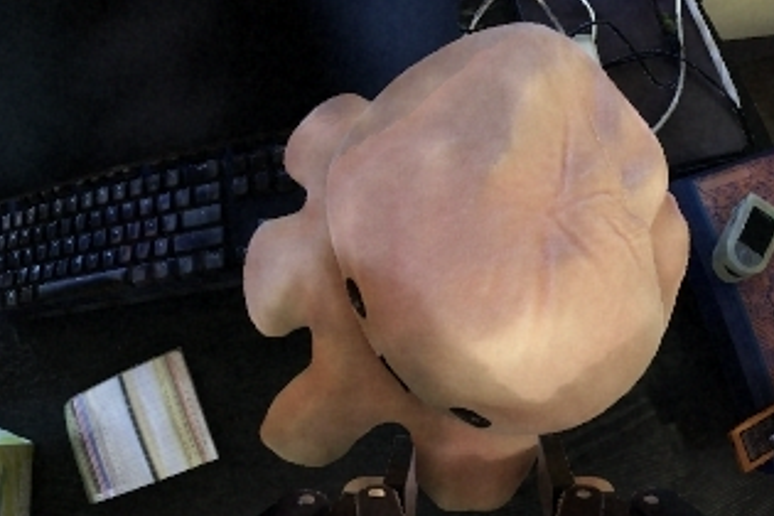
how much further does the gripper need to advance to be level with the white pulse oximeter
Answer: ~7 in
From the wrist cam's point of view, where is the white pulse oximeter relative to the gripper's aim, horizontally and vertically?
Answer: Right by 7 in and up by 2 in
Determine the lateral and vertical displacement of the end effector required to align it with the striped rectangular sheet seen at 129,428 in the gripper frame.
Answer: Left by 12 in and down by 4 in
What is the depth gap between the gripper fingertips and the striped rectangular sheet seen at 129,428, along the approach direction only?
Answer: ~8 in
